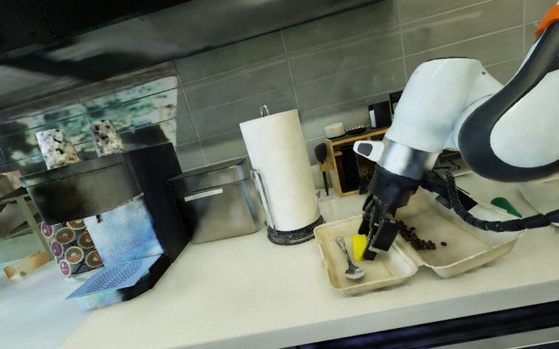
The vector from point x=434, y=234 to the paper towel holder at x=277, y=233 has a length of 34.4 centimetres.
The vector from the black canister at x=380, y=113 to the silver spoon at x=355, y=274 has a length of 54.3 centimetres.
The vector from the paper towel roll at x=288, y=153 to the yellow block at x=358, y=251 has a length of 25.6 centimetres.
